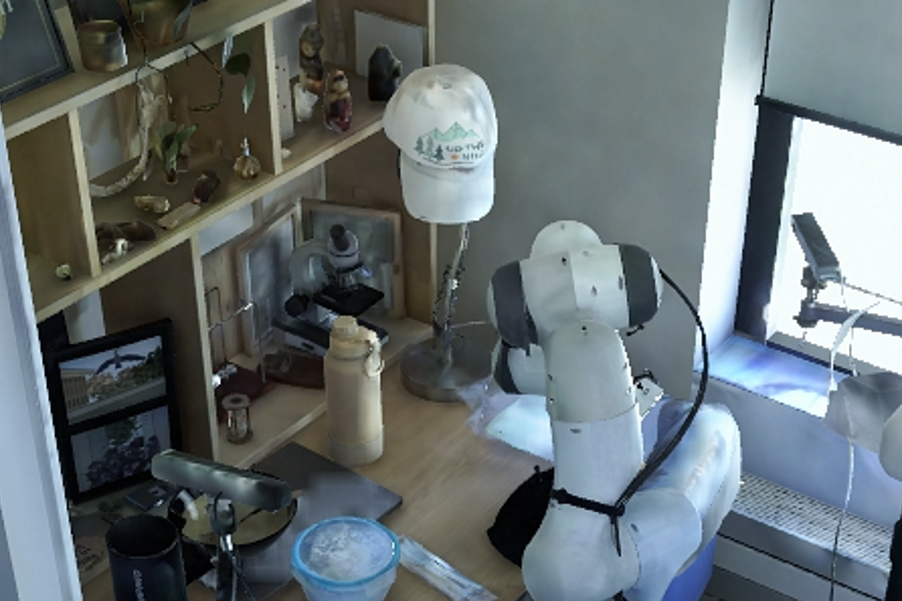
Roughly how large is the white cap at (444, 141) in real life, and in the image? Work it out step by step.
Actual size ≈ 25.1 cm
Edge pixels: (426, 67), (465, 222)
Size in the image = √((465 - 426)² + (222 - 67)²) = 160 px
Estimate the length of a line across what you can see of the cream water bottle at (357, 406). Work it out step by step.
Actual size ≈ 9.0 cm
Edge pixels: (325, 408), (379, 405)
Size in the image = √((379 - 325)² + (408 - 405)²) = 54 px
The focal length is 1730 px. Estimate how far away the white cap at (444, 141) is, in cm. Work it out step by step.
Depth = focal length · actual size / size in the image = 1730 · 25.1 / 160 = 271.4 cm
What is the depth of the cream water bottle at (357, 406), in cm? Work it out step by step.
Depth = focal length · actual size / size in the image = 1730 · 9.0 / 54 = 288.3 cm
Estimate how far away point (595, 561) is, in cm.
212.9
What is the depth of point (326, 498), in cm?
283.2
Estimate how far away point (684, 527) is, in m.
2.200
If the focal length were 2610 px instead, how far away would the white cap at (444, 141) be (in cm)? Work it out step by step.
Depth = focal length · actual size / size in the image = 2610 · 25.1 / 160 = 409.4 cm
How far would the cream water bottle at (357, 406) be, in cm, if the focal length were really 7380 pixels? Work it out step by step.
Depth = focal length · actual size / size in the image = 7380 · 9.0 / 54 = 1230.0 cm
